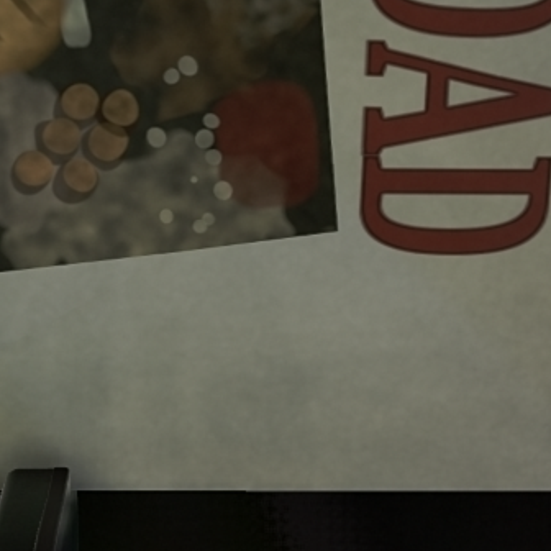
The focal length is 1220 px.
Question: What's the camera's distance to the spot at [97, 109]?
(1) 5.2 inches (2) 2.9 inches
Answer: (1)

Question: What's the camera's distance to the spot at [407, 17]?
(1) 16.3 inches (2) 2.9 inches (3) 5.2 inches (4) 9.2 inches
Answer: (3)

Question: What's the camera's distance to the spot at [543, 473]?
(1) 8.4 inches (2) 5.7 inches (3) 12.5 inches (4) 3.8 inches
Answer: (2)

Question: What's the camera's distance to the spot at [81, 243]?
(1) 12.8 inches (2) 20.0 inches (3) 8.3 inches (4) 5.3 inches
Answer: (4)

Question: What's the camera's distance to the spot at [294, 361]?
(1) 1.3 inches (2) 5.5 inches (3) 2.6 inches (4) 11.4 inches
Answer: (2)

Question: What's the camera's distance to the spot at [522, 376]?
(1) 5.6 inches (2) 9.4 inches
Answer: (1)

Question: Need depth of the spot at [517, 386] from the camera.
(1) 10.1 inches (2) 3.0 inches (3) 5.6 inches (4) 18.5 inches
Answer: (3)

